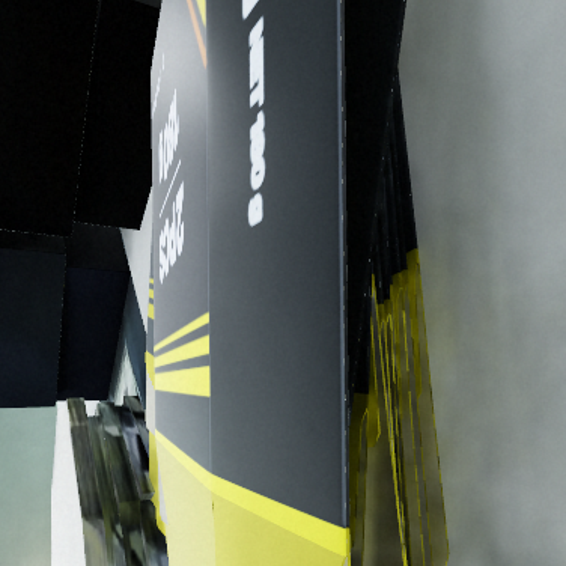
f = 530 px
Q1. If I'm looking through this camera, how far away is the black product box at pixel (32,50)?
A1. 32.0cm

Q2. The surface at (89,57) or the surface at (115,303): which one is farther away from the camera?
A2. The surface at (115,303)

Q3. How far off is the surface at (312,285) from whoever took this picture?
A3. 8.5cm

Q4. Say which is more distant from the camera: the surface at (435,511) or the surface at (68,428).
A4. The surface at (68,428)

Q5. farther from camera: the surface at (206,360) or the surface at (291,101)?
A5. The surface at (206,360)

